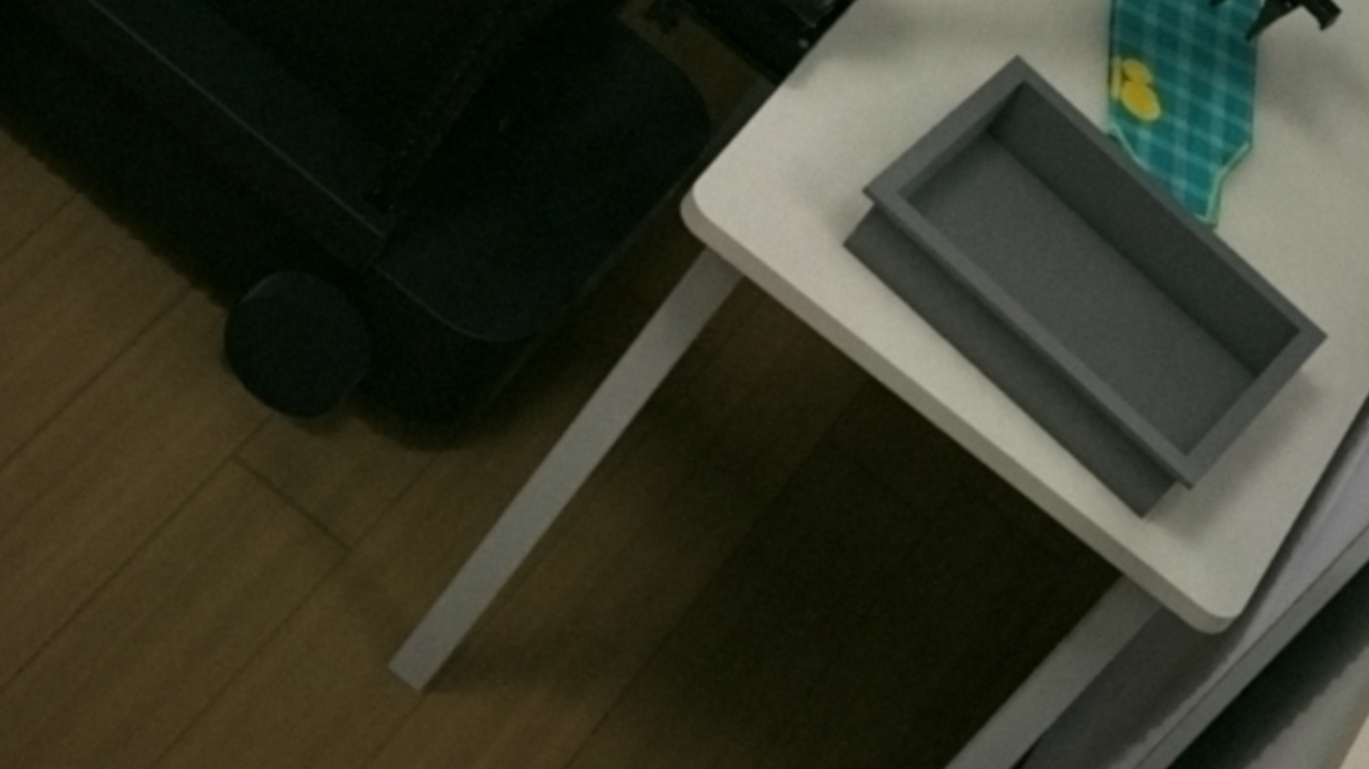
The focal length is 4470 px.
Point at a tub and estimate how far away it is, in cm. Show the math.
Pixel: (1093, 338)
Opposite edges: (917, 140), (1241, 433)
Apparent span = sqrt((1241 - 917)**2 + (433 - 140)**2) = 437 px
True span ~ 38.1 cm
Depth = focal length * true span / apparent span = 4470 * 38.1 / 437 = 389.7 cm
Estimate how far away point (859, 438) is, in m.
4.902
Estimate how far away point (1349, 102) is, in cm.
445.1
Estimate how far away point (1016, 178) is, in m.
4.089
